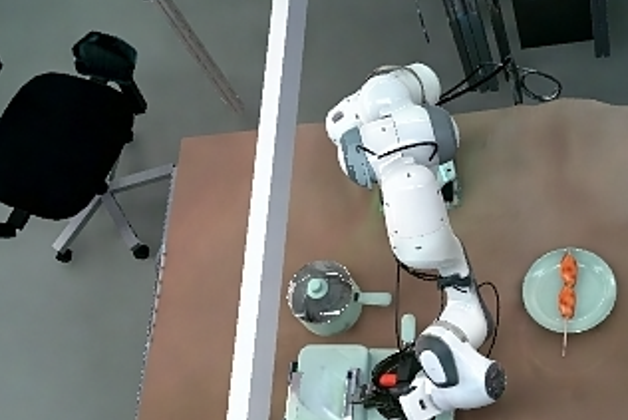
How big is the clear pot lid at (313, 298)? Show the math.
True span ≈ 15.3 cm
Edge pixels: (296, 316), (343, 269)
Span in the image = sqrt((343 - 296)^2 + (316 - 269)^2) = 66 px
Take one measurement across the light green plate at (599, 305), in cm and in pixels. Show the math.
True span ≈ 16.8 cm
Edge pixels: (590, 328), (594, 255)
Span in the image = sqrt((594 - 590)^2 + (328 - 255)^2) = 73 px
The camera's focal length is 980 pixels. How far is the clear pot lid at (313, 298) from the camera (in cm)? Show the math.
Distance from the camera = focal length * true span / span in the image = 980 * 15.3 / 66 = 227.2 cm
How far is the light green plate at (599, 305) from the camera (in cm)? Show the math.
Distance from the camera = focal length * true span / span in the image = 980 * 16.8 / 73 = 225.5 cm
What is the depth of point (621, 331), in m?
2.09
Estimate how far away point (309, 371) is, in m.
2.19
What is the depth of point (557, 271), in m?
2.18
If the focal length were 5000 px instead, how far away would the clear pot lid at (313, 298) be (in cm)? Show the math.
Distance from the camera = focal length * true span / span in the image = 5000 * 15.3 / 66 = 1159.1 cm
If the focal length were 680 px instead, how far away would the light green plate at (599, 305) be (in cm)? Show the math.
Distance from the camera = focal length * true span / span in the image = 680 * 16.8 / 73 = 156.5 cm
